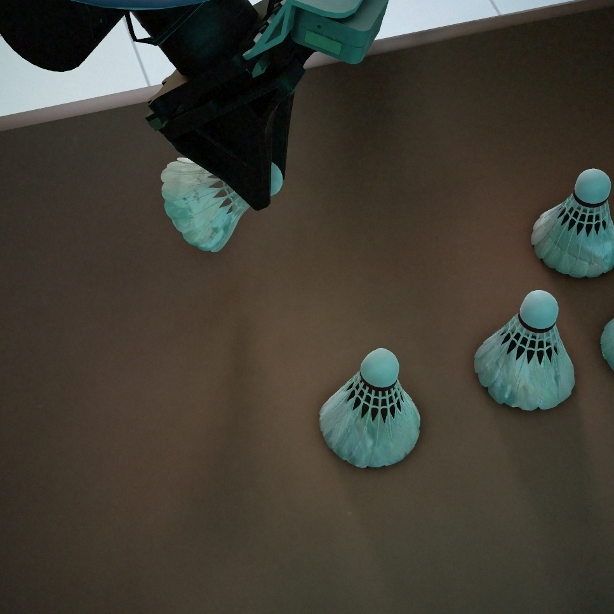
> Not the pixel distance, the real one: how far is the shuttlecock near column 195, row 202 from the spot at pixel column 567, row 488 (mm)? Number only.
290
> please estimate depth for the spot at pixel column 61, row 477
In mm, please. Number only.
761
> Estimate how far from the lens the spot at pixel column 179, row 479 is. In mm, please. Number only.
765
> As seen in the photo, which lies farther from the camera: the spot at pixel column 509, row 94 or the shuttlecock near column 195, row 202?
spot at pixel column 509, row 94
> Find the distance between the spot at pixel column 181, row 61 and the camera. In mm, please. Number only.
722
> does the spot at pixel column 567, row 488 sit further than 300 millimeters away from the lens
Reply YES or NO.
YES
> In this picture, how far from the camera is the spot at pixel column 216, row 397 (mm)? Number only.
800
> Please tell me the depth of the spot at pixel column 353, row 391 as seen from the camera. In mm, please. Number only.
807
